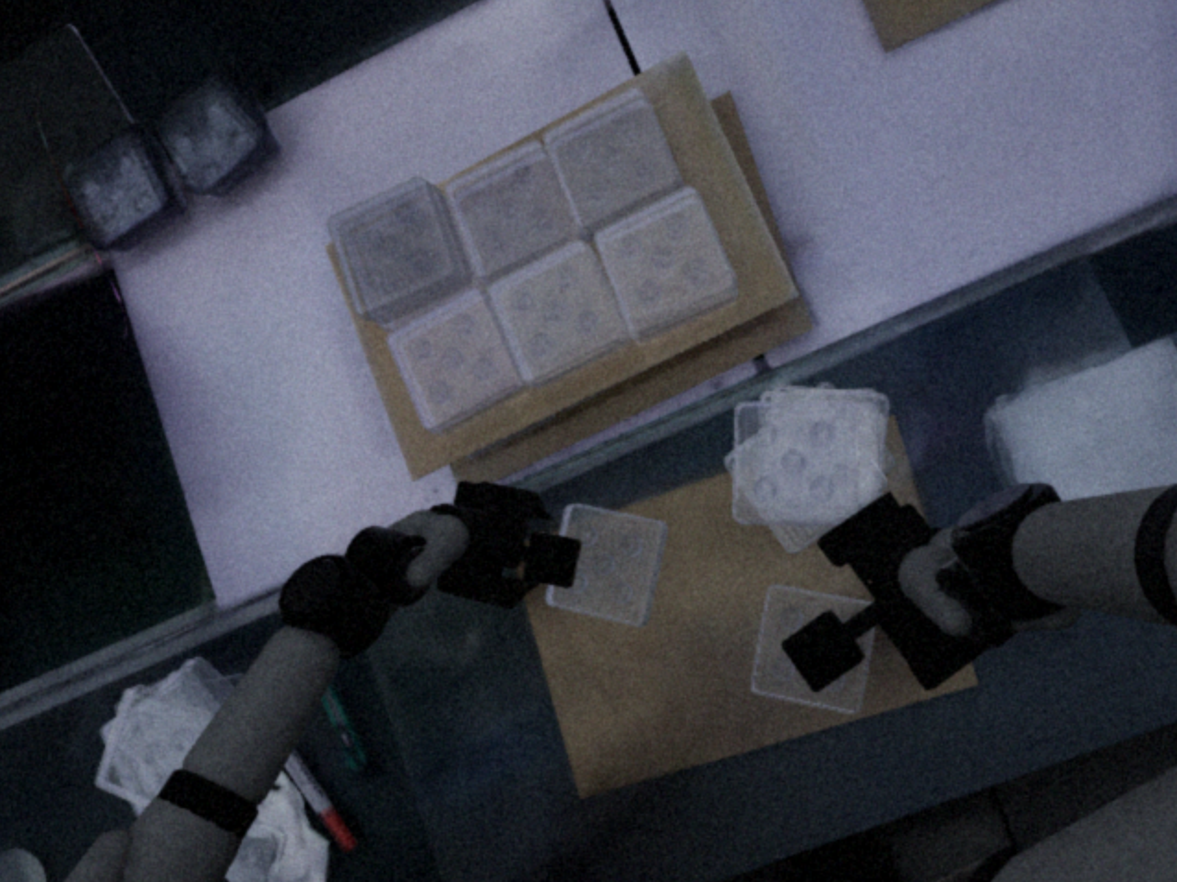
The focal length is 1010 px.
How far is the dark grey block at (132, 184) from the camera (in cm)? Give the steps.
Physical size ~ 11.3 cm
Opposite edges: (79, 218), (169, 162)
Apparent size = sqrt((169 - 79)**2 + (218 - 162)**2) = 106 px
Depth = focal length * physical size / apparent size = 1010 * 11.3 / 106 = 107.7 cm
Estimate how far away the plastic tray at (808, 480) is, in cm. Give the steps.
Physical size ~ 10.3 cm
Opposite edges: (796, 400), (796, 525)
Apparent size = 525 - 400 = 125 px
Depth = focal length * physical size / apparent size = 1010 * 10.3 / 125 = 83.2 cm
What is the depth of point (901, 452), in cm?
93.1
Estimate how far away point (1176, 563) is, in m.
0.39
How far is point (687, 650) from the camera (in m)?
0.96
